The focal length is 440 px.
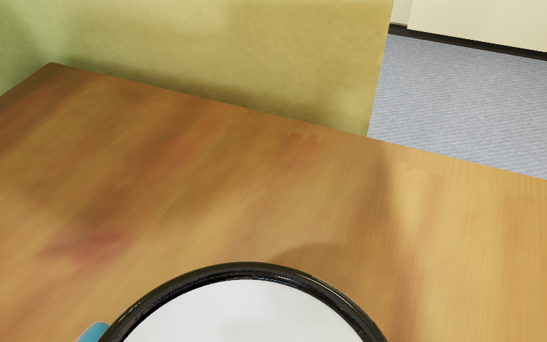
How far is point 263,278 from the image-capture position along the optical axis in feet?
0.463

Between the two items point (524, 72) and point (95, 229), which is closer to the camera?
point (95, 229)

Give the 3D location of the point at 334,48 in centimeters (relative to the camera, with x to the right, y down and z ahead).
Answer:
(4.3, -8.8, 31.7)

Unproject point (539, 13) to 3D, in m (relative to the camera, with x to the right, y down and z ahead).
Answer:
(1.023, -0.607, 1.706)

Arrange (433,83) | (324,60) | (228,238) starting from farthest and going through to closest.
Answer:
(433,83), (324,60), (228,238)

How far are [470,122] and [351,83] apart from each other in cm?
134.3

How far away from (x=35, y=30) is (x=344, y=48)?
280 mm

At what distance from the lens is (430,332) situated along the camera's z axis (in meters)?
0.211

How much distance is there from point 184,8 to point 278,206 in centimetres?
17.4

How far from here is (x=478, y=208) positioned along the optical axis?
0.266 m

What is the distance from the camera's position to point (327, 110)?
1.167 ft

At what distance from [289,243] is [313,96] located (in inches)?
5.69

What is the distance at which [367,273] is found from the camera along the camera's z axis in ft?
0.767

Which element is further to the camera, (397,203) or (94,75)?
(94,75)

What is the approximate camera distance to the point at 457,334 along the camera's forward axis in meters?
0.210

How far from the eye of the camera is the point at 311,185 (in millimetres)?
280

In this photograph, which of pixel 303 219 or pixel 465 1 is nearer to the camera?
pixel 303 219

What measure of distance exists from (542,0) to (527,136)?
596 millimetres

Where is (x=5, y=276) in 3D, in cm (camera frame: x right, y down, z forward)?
(-14.1, 5.5, 23.3)

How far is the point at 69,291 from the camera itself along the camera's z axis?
0.745ft

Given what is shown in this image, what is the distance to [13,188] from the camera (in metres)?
0.279

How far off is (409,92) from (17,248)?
1581 millimetres

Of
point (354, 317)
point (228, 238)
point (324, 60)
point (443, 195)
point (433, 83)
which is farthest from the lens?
point (433, 83)
